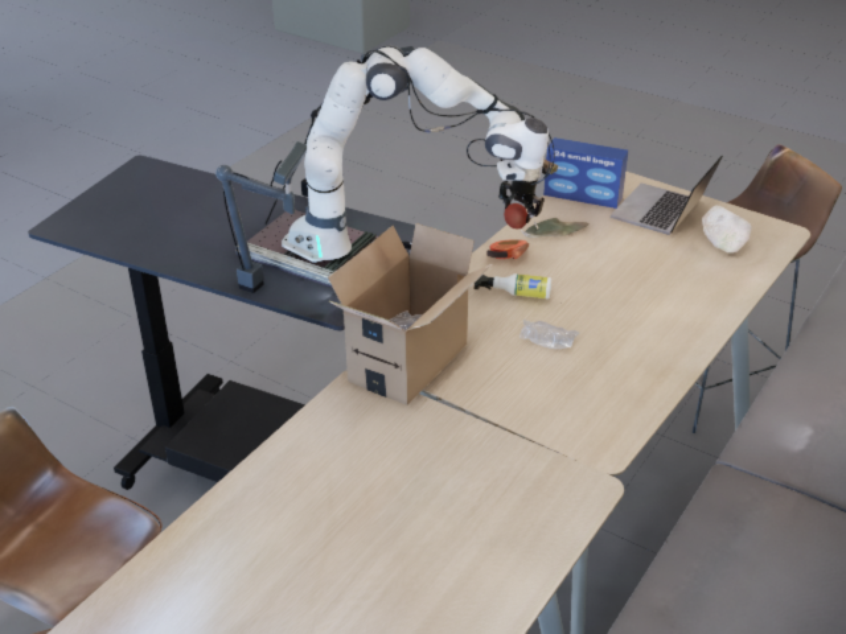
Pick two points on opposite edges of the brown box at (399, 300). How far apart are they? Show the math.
True size ≈ 51.7 cm
Endpoints: (372, 392), (423, 225)
Apparent size = sqrt((423 - 372)^2 + (392 - 225)^2) = 175 px
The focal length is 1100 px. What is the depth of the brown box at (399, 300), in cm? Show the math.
Depth = focal length * true size / apparent size = 1100 * 51.7 / 175 = 325.0 cm
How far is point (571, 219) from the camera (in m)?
3.96
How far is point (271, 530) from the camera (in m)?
2.77
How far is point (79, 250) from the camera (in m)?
3.59
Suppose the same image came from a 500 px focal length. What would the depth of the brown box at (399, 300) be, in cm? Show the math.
Depth = focal length * true size / apparent size = 500 * 51.7 / 175 = 147.7 cm
